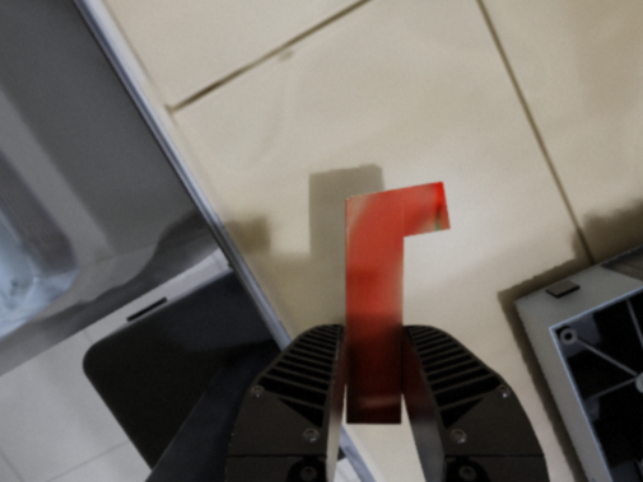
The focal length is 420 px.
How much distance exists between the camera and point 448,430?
95 millimetres

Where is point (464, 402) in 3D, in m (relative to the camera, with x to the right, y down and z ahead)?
(0.037, 0.042, 0.104)

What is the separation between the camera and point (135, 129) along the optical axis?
19.41 inches

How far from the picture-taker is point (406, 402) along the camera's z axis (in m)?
0.138

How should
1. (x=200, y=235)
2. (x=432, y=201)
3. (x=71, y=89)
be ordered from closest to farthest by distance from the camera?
1. (x=432, y=201)
2. (x=71, y=89)
3. (x=200, y=235)

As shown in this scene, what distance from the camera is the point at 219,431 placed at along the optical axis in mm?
534

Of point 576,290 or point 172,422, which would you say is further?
point 172,422

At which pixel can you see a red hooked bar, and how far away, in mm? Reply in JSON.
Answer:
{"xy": [383, 216], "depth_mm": 140}

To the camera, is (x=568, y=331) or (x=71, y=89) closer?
(x=568, y=331)

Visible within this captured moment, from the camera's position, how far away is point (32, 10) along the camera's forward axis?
1.432 ft

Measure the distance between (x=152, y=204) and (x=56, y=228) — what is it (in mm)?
142

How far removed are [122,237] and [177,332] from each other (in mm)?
549

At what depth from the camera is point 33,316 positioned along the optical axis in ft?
0.955

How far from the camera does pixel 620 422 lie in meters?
0.210

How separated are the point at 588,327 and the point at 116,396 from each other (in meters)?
0.905

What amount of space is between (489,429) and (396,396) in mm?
53

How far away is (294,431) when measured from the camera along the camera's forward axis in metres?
0.098

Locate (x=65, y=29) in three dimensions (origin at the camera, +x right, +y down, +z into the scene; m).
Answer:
(-0.274, -0.227, 0.482)
